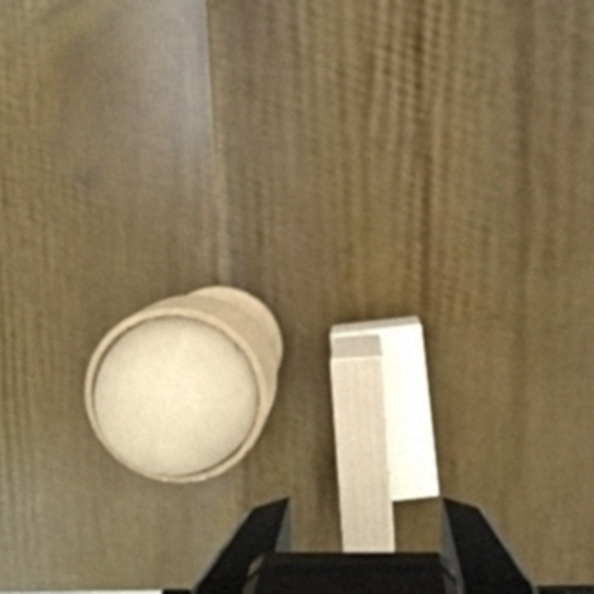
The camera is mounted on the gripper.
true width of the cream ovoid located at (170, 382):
3.8cm.
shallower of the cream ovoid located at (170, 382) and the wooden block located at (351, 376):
The cream ovoid.
